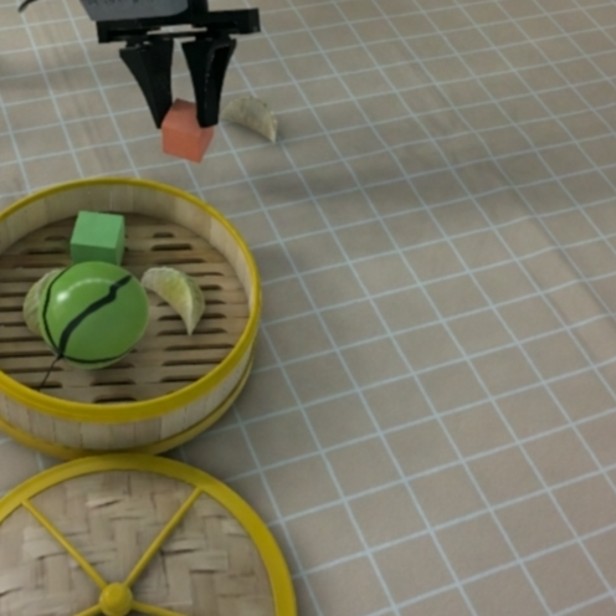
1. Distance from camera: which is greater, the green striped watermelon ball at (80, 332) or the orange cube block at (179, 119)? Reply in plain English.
That would be the orange cube block.
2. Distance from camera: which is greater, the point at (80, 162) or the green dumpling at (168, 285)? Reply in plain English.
That would be the point at (80, 162).
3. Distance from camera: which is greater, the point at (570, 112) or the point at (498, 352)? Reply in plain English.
That would be the point at (570, 112).
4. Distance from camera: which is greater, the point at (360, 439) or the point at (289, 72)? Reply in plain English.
That would be the point at (289, 72).
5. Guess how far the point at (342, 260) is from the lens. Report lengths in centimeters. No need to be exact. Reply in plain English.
Somewhere near 79 centimetres.
